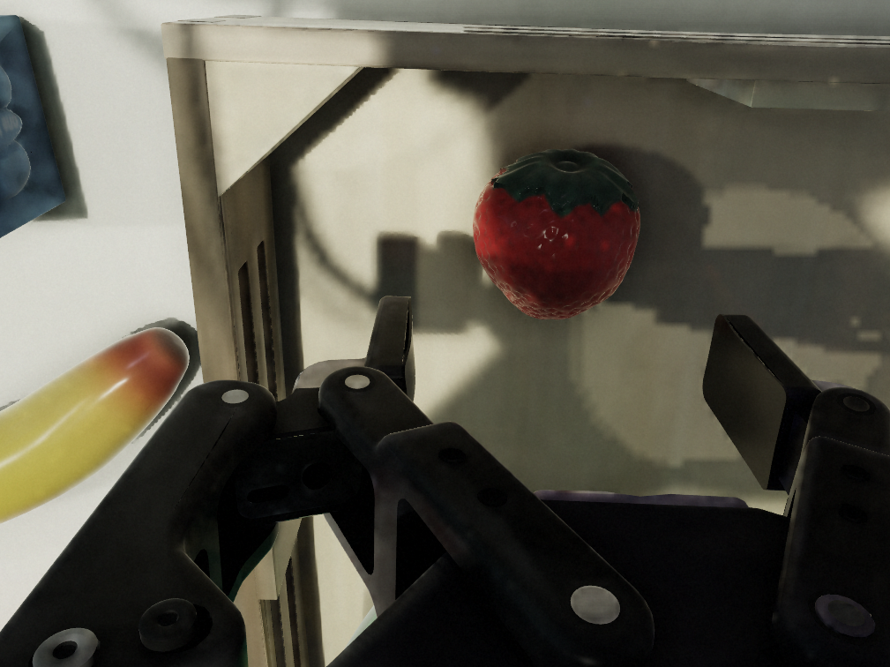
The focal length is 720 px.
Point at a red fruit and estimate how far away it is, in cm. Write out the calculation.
Position in the image: (564, 227)
Edges: (556, 149), (556, 319)
Span in the image = 319 - 149 = 170 px
True span ≈ 4.6 cm
Distance from the camera = focal length * true span / span in the image = 720 * 4.6 / 170 = 19.5 cm
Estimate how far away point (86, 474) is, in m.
0.230
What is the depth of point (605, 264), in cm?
18.6
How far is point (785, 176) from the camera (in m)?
0.215
